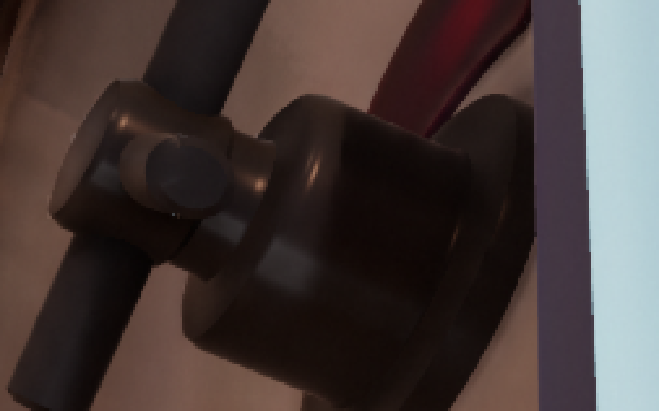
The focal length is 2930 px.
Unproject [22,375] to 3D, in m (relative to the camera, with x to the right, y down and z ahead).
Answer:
(-0.039, 0.022, 0.371)

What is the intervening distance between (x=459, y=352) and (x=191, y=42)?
0.05 metres

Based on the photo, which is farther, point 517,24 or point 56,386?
point 517,24

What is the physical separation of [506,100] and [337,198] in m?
0.03

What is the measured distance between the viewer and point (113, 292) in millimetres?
370

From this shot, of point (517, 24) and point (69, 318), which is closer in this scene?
point (69, 318)

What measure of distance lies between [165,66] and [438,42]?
75 millimetres

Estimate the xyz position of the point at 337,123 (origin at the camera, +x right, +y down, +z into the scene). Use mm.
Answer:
(1, -10, 370)

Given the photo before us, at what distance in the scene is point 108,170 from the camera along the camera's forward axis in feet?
1.20

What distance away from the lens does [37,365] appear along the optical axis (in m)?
0.37

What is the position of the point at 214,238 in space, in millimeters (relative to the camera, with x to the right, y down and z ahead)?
(-14, 4, 370)

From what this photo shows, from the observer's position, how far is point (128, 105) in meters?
0.37

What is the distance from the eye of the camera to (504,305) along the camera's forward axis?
35.8 centimetres

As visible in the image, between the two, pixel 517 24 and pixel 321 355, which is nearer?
pixel 321 355

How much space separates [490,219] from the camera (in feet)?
1.18

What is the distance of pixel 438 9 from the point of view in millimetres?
447

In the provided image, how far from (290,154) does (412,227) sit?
0.02m

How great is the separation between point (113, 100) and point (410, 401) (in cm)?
5.4

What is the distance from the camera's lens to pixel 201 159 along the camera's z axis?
343 mm

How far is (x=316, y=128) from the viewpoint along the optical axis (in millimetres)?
368
